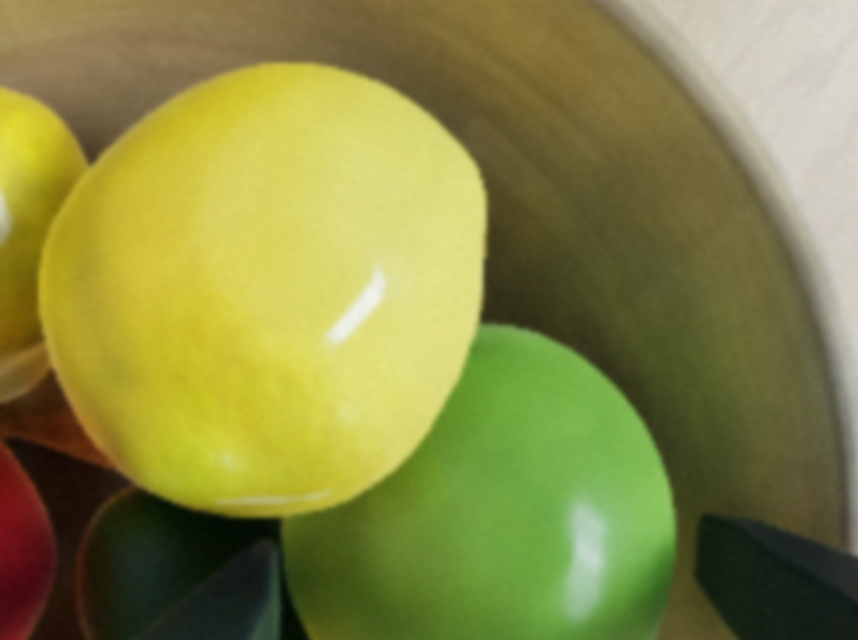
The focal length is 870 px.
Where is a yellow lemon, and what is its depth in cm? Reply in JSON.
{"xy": [334, 295], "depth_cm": 11.0}
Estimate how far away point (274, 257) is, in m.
0.11
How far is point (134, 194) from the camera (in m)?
0.11
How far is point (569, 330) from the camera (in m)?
0.19
